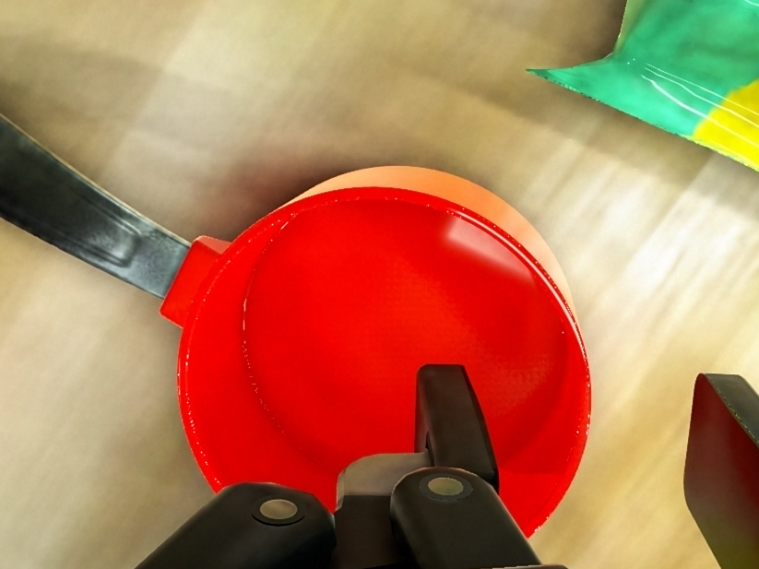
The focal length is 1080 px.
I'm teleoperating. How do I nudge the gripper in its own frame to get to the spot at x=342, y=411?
37 millimeters to the left, 23 millimeters down, 54 millimeters forward
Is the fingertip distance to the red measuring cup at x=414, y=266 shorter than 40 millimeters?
no
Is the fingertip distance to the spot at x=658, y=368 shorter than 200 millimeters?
yes
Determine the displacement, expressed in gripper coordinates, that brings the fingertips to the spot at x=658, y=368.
33 millimeters to the right, 19 millimeters down, 70 millimeters forward
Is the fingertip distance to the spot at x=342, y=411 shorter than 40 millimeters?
no
